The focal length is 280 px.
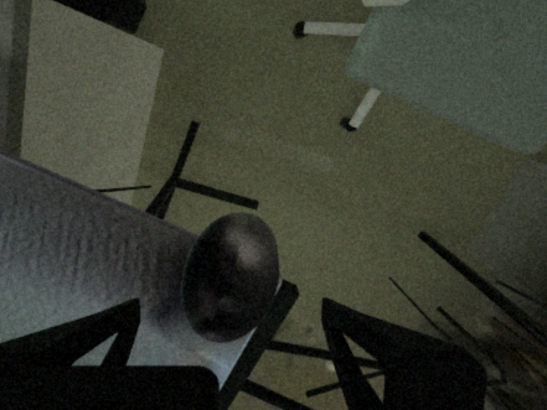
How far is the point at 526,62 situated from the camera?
0.58 meters

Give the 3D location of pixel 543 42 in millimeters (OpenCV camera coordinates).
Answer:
(497, -316, 569)

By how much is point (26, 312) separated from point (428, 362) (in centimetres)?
26.4

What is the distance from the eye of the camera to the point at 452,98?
59.2cm

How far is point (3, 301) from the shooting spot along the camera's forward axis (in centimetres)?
19.9

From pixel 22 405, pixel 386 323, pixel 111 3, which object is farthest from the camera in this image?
pixel 111 3

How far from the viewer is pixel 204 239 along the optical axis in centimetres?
18.5

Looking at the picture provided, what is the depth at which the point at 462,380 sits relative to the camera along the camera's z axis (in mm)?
94

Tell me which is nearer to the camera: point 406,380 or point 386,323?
point 406,380

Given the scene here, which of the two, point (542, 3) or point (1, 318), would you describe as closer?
point (1, 318)

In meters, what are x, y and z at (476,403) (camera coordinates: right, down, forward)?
(0.054, 0.054, 0.096)

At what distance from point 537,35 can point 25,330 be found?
87.6 centimetres

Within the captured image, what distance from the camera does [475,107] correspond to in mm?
606

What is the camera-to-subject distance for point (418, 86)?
0.57 m

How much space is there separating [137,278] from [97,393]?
149mm

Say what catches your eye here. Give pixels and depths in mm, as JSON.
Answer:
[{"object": "chair", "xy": [511, 41], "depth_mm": 560}, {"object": "black mouse", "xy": [231, 245], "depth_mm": 176}]

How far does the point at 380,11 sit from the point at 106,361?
63.8 cm

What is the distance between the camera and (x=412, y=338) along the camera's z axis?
0.10 m
